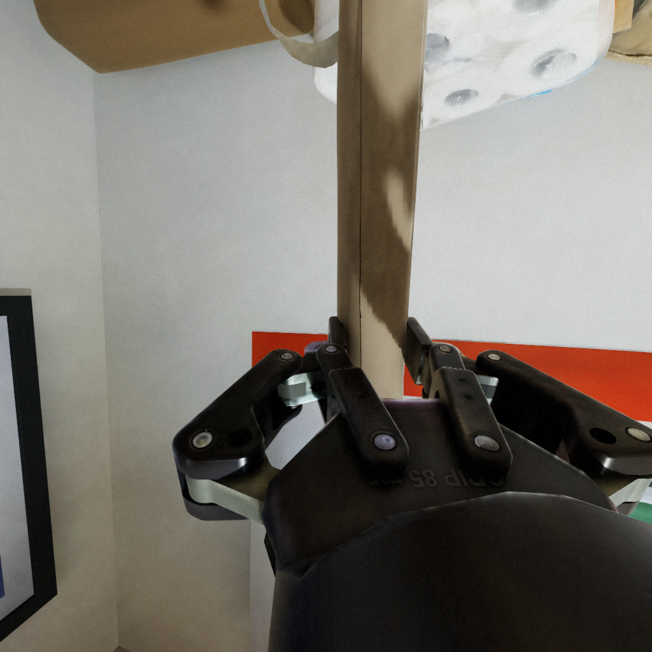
Query: What is the depth value of the cardboard tube at pixel (389, 111)?
Result: 137mm.
Query: What is the depth value of pixel (125, 351)?
Result: 881mm.
Query: What is the depth value of pixel (267, 160)?
Result: 702mm.
Query: What is the depth value of pixel (471, 32)?
Result: 327mm.
Query: What is the depth value of pixel (258, 193)?
Result: 716mm.
